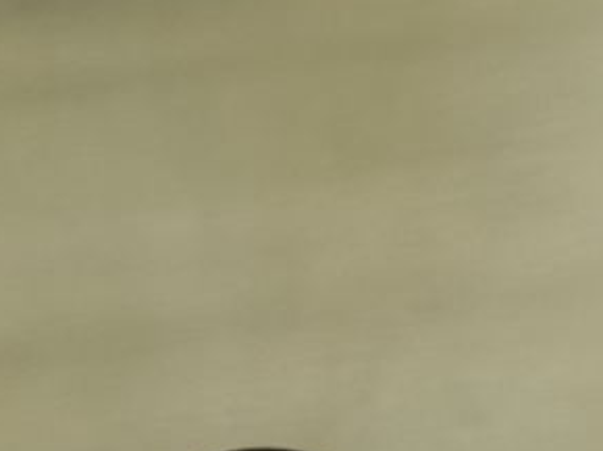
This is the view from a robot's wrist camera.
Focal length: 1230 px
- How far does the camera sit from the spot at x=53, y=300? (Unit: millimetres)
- 198 mm or so.
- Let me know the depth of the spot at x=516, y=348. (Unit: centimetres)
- The spot at x=516, y=348 sits about 20 cm away.
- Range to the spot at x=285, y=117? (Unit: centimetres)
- Approximately 18 cm.
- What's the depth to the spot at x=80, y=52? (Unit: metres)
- I'd say 0.18 m.
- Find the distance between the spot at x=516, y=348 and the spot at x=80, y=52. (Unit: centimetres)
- Somewhere around 8 cm.
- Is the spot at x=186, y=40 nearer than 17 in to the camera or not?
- Yes
